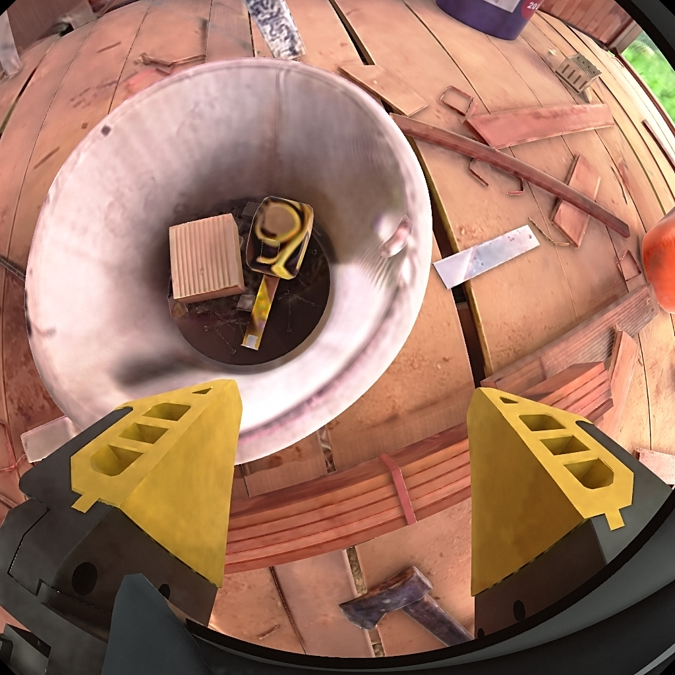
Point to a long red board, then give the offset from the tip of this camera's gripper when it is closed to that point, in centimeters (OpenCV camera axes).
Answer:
(505, 133), offset (29.0, -37.8, 33.5)

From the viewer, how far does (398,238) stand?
15.9 centimetres

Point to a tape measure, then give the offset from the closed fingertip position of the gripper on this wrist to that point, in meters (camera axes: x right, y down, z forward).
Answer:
(281, 250), offset (-0.058, -0.099, 0.191)

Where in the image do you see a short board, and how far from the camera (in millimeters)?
[571, 216], 432 millimeters

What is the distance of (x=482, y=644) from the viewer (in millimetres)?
9

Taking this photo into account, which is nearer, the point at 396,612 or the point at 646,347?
the point at 396,612

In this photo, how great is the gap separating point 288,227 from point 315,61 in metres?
0.432

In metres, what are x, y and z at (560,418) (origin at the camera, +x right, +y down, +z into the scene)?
(0.058, 0.021, 0.067)

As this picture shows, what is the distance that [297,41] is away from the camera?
0.383 meters

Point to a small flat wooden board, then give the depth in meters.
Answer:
(378, 79), 0.431 meters

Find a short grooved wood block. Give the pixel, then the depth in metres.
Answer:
[200, 245], 0.289 metres

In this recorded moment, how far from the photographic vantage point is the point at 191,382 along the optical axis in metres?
0.262

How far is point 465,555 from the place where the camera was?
1.124 feet

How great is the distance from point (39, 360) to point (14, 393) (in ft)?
1.122

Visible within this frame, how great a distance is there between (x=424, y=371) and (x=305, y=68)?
13.17 inches

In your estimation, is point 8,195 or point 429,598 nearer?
point 429,598

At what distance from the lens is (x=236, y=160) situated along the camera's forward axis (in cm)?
28.1

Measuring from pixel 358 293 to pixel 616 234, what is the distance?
61.8 cm

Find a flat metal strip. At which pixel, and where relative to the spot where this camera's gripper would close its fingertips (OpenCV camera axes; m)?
[498,249], offset (0.222, -0.143, 0.307)

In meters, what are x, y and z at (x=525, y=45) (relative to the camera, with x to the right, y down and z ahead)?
(0.554, -0.861, 0.549)

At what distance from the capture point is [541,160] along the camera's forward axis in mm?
455

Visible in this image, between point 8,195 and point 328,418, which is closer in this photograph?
point 328,418

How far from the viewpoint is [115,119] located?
0.167 meters
